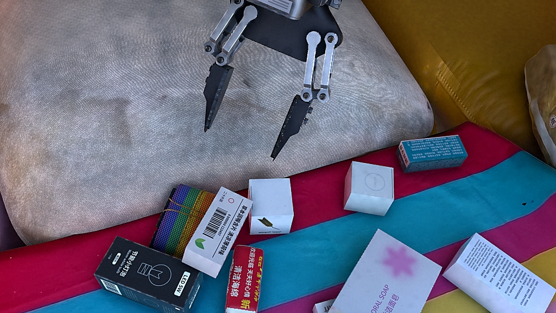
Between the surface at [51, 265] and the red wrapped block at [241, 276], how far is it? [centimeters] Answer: 18 cm.
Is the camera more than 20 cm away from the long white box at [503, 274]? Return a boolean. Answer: True
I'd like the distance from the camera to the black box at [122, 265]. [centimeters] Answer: 42 cm.
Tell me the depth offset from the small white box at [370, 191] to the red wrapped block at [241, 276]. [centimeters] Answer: -7 cm.
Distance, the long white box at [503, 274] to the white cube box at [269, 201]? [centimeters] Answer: 23 cm.
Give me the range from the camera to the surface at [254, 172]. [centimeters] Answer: 52 cm.
